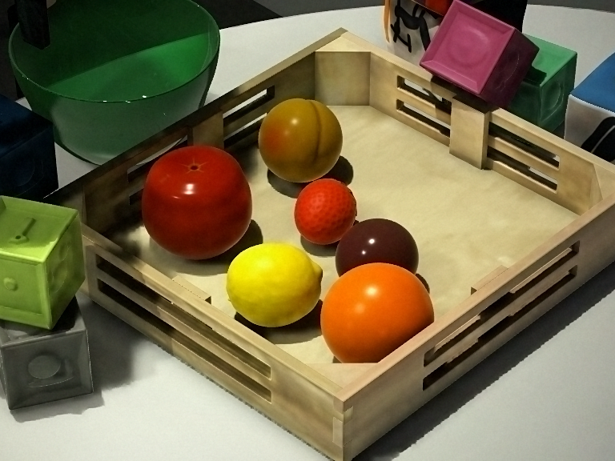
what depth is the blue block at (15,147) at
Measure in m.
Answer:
1.33 metres
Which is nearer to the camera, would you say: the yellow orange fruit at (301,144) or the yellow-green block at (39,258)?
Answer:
the yellow-green block
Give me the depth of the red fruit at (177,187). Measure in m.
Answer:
1.37 metres
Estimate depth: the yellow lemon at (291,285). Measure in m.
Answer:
1.32 metres
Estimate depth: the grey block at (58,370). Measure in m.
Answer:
1.29 metres
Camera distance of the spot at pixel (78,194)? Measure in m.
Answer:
1.38 metres
